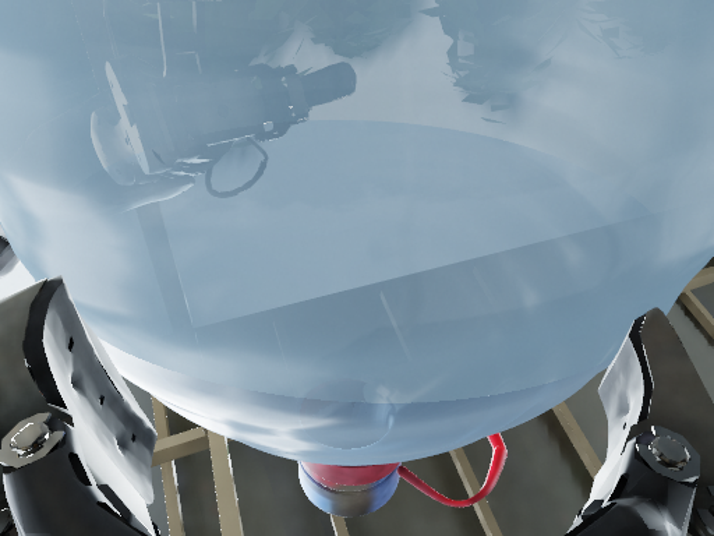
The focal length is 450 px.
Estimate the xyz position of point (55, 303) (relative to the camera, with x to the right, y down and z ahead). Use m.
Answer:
(-0.057, 0.007, 0.085)

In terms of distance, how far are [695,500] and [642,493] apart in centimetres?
1.5

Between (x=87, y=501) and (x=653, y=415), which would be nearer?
(x=87, y=501)

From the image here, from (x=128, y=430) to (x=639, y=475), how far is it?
109 mm

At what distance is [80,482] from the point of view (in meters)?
0.064

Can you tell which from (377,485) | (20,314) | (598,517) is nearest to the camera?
(598,517)

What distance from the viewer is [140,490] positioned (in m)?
0.106

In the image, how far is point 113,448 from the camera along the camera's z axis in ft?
0.334

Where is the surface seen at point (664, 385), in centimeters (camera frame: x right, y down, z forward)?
(5.9, 2.3, 8.7)

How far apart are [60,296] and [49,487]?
0.039 m

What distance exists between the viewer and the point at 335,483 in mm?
248

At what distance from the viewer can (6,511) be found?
0.239 feet

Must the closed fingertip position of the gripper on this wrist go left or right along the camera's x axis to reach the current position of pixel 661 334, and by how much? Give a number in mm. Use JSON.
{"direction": "right", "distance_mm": 63}

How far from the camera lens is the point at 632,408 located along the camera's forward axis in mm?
91

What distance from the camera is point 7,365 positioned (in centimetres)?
7.4

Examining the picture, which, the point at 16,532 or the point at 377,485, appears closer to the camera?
the point at 16,532

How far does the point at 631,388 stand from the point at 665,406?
0.010 m

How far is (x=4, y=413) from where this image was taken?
2.86 inches

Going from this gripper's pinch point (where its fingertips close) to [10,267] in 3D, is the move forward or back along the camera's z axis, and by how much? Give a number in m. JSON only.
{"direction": "forward", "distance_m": 0.434}

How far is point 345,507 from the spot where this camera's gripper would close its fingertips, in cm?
18.6

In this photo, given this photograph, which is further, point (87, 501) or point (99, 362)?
point (99, 362)

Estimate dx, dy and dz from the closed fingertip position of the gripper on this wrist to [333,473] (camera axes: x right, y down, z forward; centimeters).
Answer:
(-1.4, 10.6, 11.1)

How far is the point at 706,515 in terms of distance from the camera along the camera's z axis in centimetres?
6.9

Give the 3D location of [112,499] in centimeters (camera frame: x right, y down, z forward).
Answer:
(-3.6, 3.3, 6.6)

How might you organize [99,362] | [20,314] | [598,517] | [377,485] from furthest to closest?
[377,485]
[99,362]
[20,314]
[598,517]
